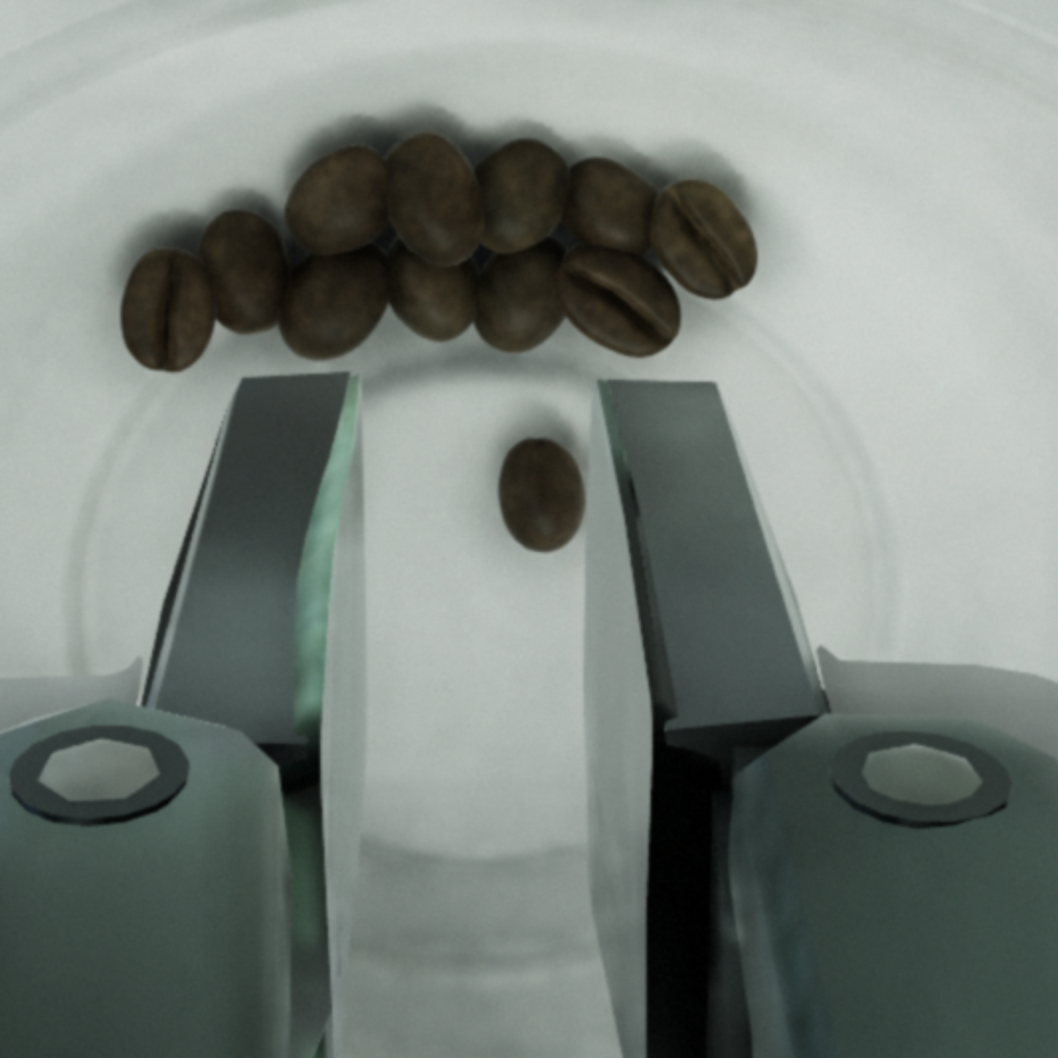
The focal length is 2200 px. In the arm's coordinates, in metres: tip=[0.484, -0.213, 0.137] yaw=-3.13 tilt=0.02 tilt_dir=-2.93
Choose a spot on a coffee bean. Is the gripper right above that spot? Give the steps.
Coffee bean: at (529, 517)
Where the gripper would land: (437, 224)
Error right in the picture ≈ 0.008 m
Error up in the picture ≈ -0.026 m
Picture right, in the arm's axes = (cos(yaw), sin(yaw)) = (cos(-3.13), sin(-3.13)) = (-1.000, -0.012)
Picture up, in the arm's axes = (-sin(yaw), cos(yaw)) = (0.012, -1.000)
Move = error right × picture right + error up × picture up = 0.008 × (-1.000, -0.012) + (-0.026) × (0.012, -1.000) = (-0.008, 0.026) m
New position = tip + move = (0.484, -0.213) + (-0.008, 0.026) = (0.476, -0.187) m
Distance to move = √((-0.008)² + 0.026²) = 0.027 m
Lined up (within 0.02 m)? 0.027 ≥ 0.02, so no
